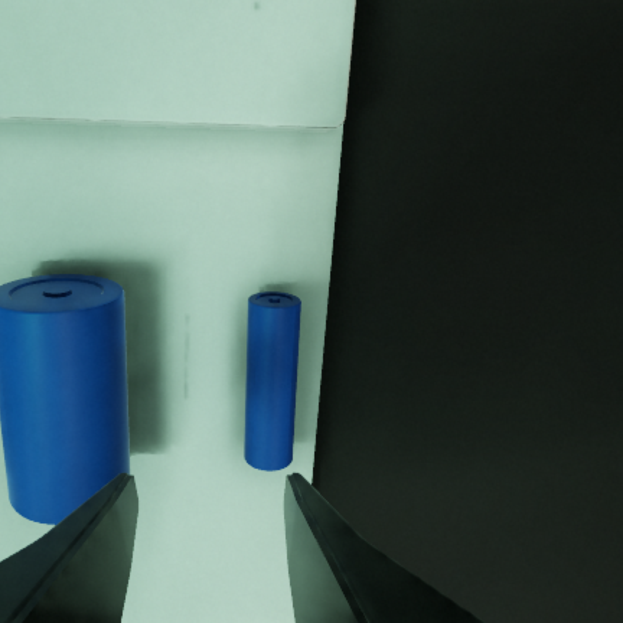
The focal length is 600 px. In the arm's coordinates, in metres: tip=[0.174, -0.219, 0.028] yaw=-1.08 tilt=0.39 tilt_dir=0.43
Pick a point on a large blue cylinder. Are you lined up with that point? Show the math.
Large blue cylinder: pixel (43, 336)
Spot straight below the gripper: (211, 371)
Gap right in the image ≈ -0.038 m
Gap up in the image ≈ 0.025 m
Image right, in the arm's axes = (cos(yaw), sin(yaw)) = (cos(-1.08), sin(-1.08)) = (0.471, -0.882)
Image up, in the arm's axes = (-sin(yaw), cos(yaw)) = (0.882, 0.471)
Move = gap right × image right + gap up × image up = -0.038 × (0.471, -0.882) + 0.025 × (0.882, 0.471) = (0.004, 0.045) m
Target = tip + move = (0.174, -0.219) + (0.004, 0.045) = (0.178, -0.174) m
Distance to move = √(0.004² + 0.045²) = 0.045 m
Lined up (within 0.02 m)? 0.045 ≥ 0.02, so no
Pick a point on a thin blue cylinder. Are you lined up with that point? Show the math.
Thin blue cylinder: pixel (280, 328)
Spot straight below the gripper: (211, 371)
Gap right in the image ≈ 0.018 m
Gap up in the image ≈ 0.019 m
Image right, in the arm's axes = (cos(yaw), sin(yaw)) = (cos(-1.08), sin(-1.08)) = (0.471, -0.882)
Image up, in the arm's axes = (-sin(yaw), cos(yaw)) = (0.882, 0.471)
Move = gap right × image right + gap up × image up = 0.018 × (0.471, -0.882) + 0.019 × (0.882, 0.471) = (0.025, -0.007) m
Target = tip + move = (0.174, -0.219) + (0.025, -0.007) = (0.199, -0.226) m
Distance to move = √(0.025² + (-0.007)²) = 0.026 m
Lined up (within 0.02 m)? 0.026 ≥ 0.02, so no
